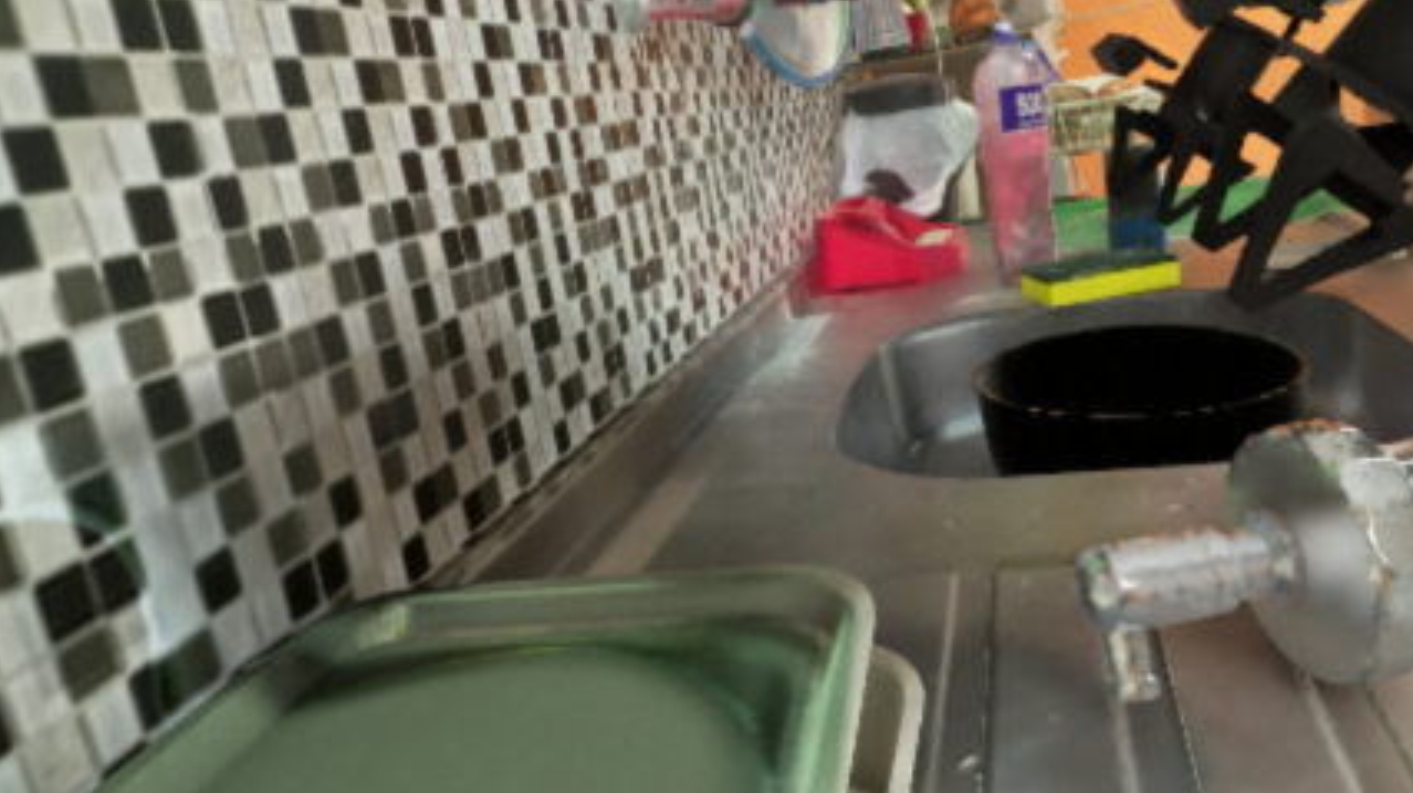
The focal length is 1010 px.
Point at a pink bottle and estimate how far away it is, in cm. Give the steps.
Position in the image: (1026, 217)
Endpoints: (1005, 53), (1028, 264)
Apparent span = sqrt((1028 - 1005)^2 + (264 - 53)^2) = 212 px
Physical span ≈ 18.8 cm
Distance from the camera = focal length * physical span / apparent span = 1010 * 18.8 / 212 = 89.6 cm
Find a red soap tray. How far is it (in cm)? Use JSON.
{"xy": [847, 263], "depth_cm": 107.5}
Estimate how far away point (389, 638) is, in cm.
33.5
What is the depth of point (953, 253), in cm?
108.7
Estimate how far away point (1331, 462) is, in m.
0.282
